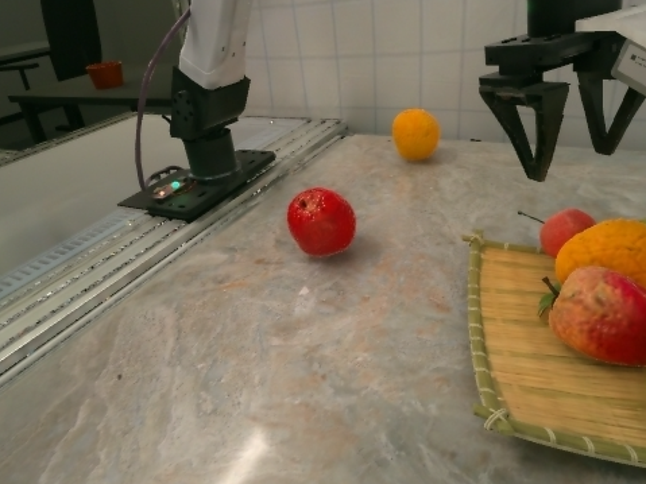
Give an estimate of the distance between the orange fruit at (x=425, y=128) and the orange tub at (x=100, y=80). 112.0 cm
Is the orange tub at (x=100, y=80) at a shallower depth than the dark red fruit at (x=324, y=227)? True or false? False
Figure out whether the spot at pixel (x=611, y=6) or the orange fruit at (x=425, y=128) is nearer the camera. The spot at pixel (x=611, y=6)
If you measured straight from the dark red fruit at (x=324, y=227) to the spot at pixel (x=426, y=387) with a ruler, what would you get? 17.1 cm
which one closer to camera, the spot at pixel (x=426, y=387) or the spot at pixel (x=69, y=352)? The spot at pixel (x=426, y=387)
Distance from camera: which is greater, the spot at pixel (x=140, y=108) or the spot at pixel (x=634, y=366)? The spot at pixel (x=140, y=108)
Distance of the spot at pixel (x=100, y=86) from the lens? 138.9 cm
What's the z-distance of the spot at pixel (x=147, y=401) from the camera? 32.8 cm
